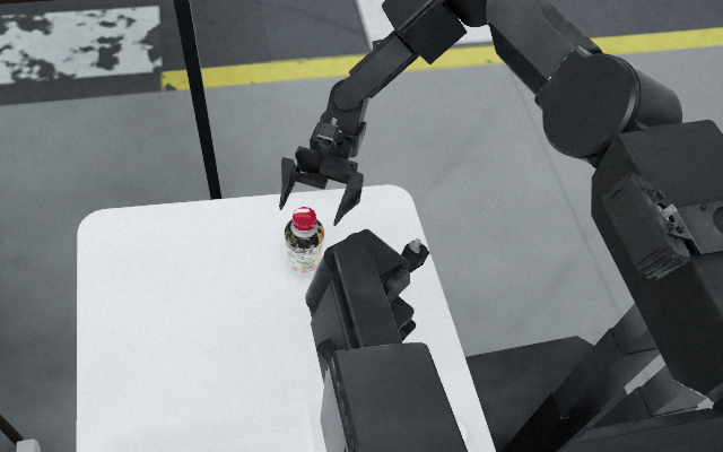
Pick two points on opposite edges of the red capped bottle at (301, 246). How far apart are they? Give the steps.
Physical span ≈ 6.5 cm
Edge pixels: (284, 246), (324, 246)
Span in pixels = 324 − 284 = 40 px
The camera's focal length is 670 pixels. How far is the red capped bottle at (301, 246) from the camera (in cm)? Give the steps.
Distance = focal length × physical span / span in pixels = 670 × 6.5 / 40 = 108.9 cm
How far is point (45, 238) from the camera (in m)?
2.033
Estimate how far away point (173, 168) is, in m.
2.216
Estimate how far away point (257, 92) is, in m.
2.439
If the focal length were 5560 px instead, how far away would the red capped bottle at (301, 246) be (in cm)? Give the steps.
Distance = focal length × physical span / span in pixels = 5560 × 6.5 / 40 = 903.5 cm
